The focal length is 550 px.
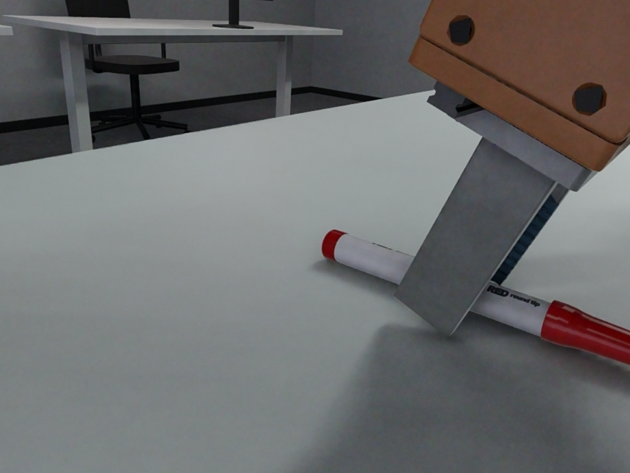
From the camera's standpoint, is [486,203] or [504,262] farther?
[504,262]

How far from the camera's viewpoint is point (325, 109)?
1.908 feet

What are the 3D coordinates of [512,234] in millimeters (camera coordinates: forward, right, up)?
(159, 57, 1)

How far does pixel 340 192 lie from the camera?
0.327m

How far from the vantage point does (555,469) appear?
0.136 metres

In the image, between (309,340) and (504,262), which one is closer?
(309,340)

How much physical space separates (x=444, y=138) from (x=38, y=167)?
324 mm

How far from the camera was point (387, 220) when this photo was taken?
0.947 feet

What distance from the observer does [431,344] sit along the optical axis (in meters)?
0.183

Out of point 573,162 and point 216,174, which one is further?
point 216,174

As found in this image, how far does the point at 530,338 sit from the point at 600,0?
0.129 m

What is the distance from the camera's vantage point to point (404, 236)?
10.63 inches

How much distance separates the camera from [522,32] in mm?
97

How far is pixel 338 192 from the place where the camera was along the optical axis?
327mm

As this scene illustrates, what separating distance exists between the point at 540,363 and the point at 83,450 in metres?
0.137

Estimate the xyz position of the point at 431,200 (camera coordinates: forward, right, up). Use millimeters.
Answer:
(324, 69, 21)

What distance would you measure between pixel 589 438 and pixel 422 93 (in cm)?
65.3
